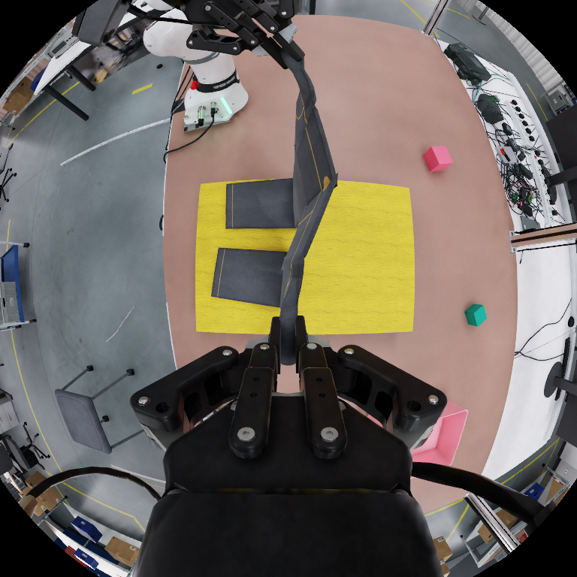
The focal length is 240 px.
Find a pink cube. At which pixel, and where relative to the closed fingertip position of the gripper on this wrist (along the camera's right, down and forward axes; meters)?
(434, 158), offset (0.435, -0.416, 0.378)

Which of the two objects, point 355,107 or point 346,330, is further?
point 355,107

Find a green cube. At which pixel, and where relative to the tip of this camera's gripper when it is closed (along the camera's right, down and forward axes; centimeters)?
(477, 313), offset (56.6, 4.7, 39.0)

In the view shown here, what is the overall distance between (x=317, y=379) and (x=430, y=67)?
1.263 m

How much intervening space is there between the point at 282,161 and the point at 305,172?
434 millimetres

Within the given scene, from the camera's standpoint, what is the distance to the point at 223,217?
1.715ft

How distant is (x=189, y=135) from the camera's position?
0.603 metres

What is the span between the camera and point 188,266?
2.014 feet

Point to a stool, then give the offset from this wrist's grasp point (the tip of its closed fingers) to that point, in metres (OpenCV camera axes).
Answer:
(77, 424), offset (-1.376, 0.854, 0.763)

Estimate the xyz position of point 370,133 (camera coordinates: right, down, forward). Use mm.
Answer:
(253, -477, 594)

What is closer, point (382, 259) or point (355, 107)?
point (382, 259)

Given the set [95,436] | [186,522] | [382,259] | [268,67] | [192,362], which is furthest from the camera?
[95,436]

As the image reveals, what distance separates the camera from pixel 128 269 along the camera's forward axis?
1.385 m

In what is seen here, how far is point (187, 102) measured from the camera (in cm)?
51.7

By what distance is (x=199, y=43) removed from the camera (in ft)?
0.423

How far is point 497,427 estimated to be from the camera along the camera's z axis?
61.3cm

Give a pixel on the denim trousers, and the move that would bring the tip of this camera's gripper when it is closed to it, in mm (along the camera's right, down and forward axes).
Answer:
[312,149], offset (23, -161, 38)

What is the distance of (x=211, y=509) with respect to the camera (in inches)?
1.05

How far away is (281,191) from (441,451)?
38.11 inches

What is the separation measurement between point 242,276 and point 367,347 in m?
0.380

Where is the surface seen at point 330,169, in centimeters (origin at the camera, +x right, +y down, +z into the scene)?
(3.5, -9.9, 17.8)
